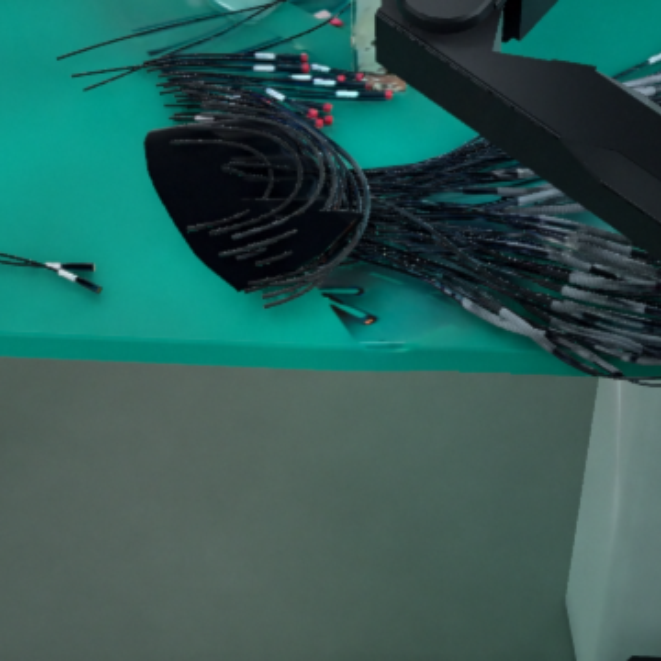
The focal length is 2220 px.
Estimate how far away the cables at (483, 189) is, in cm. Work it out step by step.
Real size ≈ 14.2 cm
Edge pixels: (391, 186), (541, 191)
Apparent size = sqrt((541 - 391)^2 + (191 - 186)^2) = 150 px
Distance = focal length * real size / apparent size = 2220 * 14.2 / 150 = 210.2 cm
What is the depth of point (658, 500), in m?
2.325
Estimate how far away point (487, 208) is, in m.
2.097
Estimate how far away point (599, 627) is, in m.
2.503
